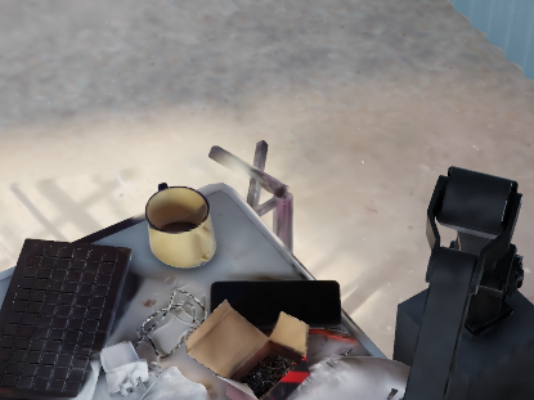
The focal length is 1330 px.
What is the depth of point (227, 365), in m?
1.563
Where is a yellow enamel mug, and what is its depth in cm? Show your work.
Pixel: (194, 236)
Edge pixels: (173, 186), (186, 267)
Apparent size = sqrt((186 - 173)^2 + (267 - 186)^2) = 82 px
True size ≈ 10.4 cm
Distance from the camera = focal length * true size / apparent size = 1330 * 10.4 / 82 = 168.7 cm
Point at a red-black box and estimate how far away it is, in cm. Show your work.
Pixel: (219, 344)
Edge pixels: (216, 308), (295, 388)
Apparent size = sqrt((295 - 216)^2 + (388 - 308)^2) = 112 px
True size ≈ 13.5 cm
Distance from the camera = focal length * true size / apparent size = 1330 * 13.5 / 112 = 160.3 cm
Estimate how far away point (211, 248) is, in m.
1.704
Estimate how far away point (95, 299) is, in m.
1.650
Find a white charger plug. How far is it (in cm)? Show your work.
Pixel: (120, 371)
Edge pixels: (119, 343), (130, 387)
Apparent size = sqrt((130 - 119)^2 + (387 - 343)^2) = 45 px
True size ≈ 5.3 cm
Distance from the camera = focal length * true size / apparent size = 1330 * 5.3 / 45 = 156.6 cm
